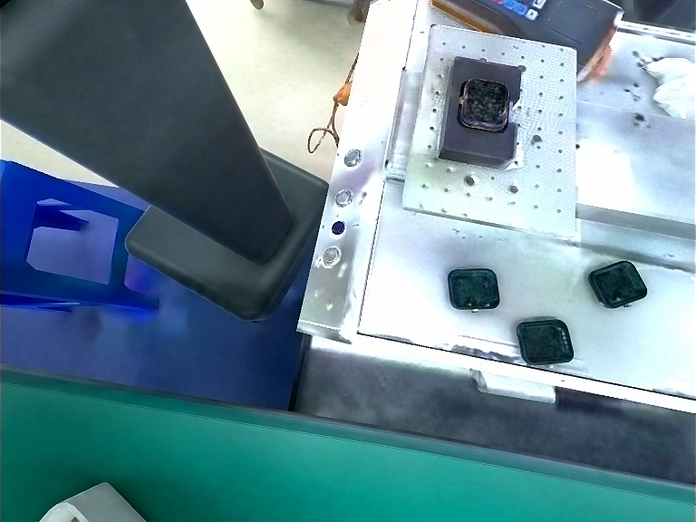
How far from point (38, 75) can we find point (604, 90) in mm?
525

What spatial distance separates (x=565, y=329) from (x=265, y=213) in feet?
1.698

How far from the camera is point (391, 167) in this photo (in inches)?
9.51

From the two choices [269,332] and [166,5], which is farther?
[269,332]

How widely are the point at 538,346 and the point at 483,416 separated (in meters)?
0.144

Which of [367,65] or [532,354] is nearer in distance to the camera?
[532,354]

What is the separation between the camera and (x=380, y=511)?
17.8cm

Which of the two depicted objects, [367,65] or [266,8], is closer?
[367,65]

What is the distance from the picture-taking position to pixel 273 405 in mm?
858

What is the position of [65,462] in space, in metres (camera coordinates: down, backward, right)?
(0.142, -0.181, -0.199)

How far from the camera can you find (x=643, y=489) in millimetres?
184

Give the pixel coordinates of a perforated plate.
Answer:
[540, 141]

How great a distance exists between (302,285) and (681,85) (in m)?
0.899

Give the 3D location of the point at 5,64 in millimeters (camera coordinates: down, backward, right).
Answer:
(-119, -155, -207)

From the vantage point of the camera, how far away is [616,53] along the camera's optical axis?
0.309 m

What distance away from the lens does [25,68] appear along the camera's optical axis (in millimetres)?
162

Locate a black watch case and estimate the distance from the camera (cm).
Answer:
[609, 283], 24.9 cm

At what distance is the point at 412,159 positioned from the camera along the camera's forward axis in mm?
228

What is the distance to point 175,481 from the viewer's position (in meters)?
0.180
